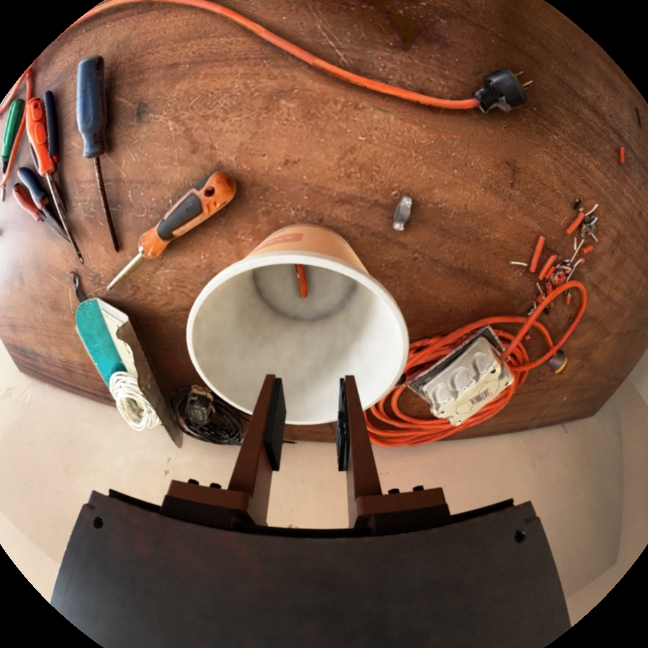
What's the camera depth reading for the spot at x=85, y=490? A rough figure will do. I'd estimate 11 in.
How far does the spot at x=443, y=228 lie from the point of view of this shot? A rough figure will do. Looks like 9 in.
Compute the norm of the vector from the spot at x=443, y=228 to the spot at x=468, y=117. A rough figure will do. approx 4 in
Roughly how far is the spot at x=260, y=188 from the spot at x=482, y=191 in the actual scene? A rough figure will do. I get 8 in.
